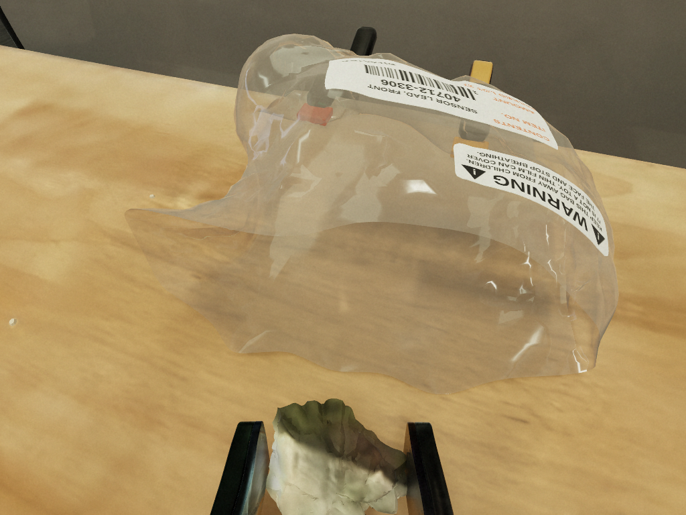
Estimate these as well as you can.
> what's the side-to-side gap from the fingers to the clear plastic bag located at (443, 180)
Right by 4.0 centimeters
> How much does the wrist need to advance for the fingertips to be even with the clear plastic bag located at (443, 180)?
6.7 centimeters
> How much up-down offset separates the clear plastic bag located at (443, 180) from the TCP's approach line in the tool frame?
Up by 5.8 centimeters
